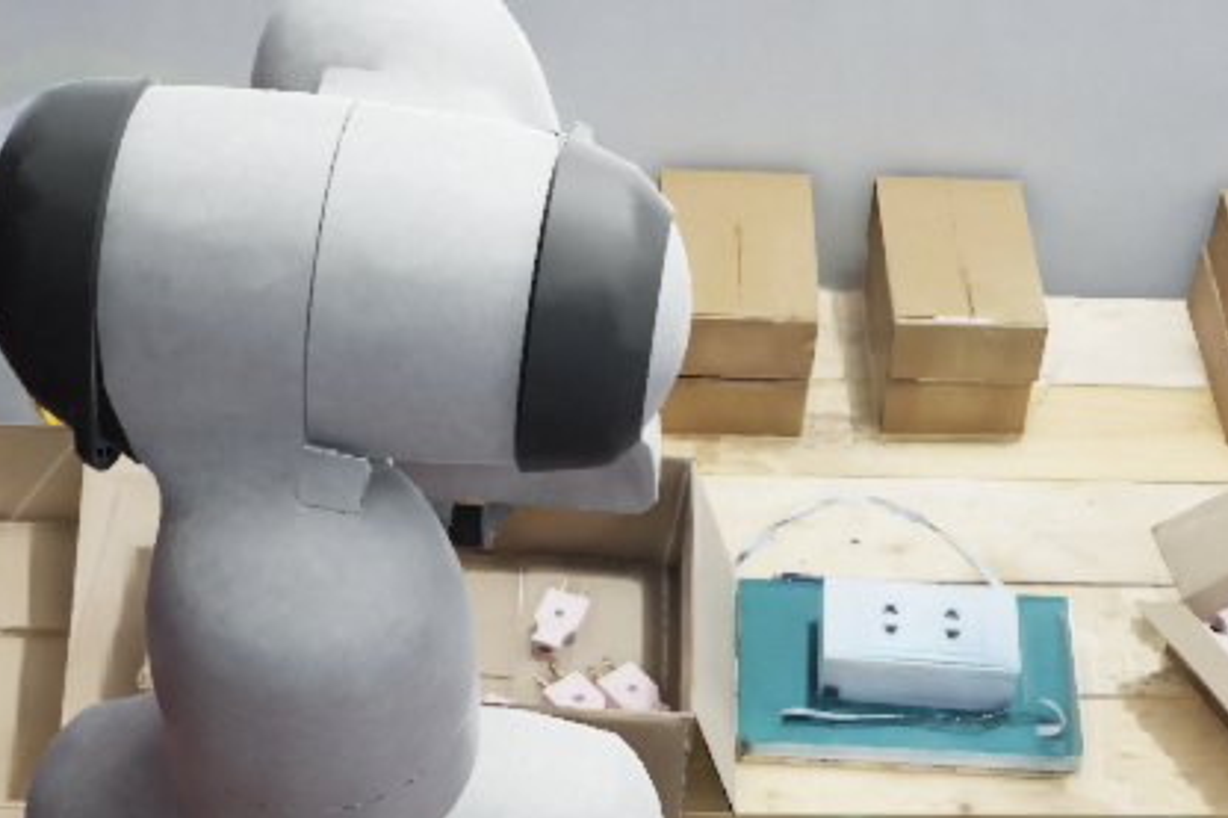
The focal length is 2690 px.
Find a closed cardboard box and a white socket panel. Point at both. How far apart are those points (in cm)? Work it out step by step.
Closed cardboard box: at (978, 270), depth ~ 176.4 cm
White socket panel: at (872, 627), depth ~ 161.5 cm
Difference in the image plane ~ 24.6 cm
Depth difference = 176.4 - 161.5 = 14.9 cm
Total distance = sqrt(difference in the image plane**2 + depth difference**2) = sqrt(24.6**2 + 14.9**2) = 28.8 cm
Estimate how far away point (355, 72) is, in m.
0.87
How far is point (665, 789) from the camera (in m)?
1.52
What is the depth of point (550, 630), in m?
1.63
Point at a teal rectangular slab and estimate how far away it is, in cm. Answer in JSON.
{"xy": [774, 603], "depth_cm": 167.2}
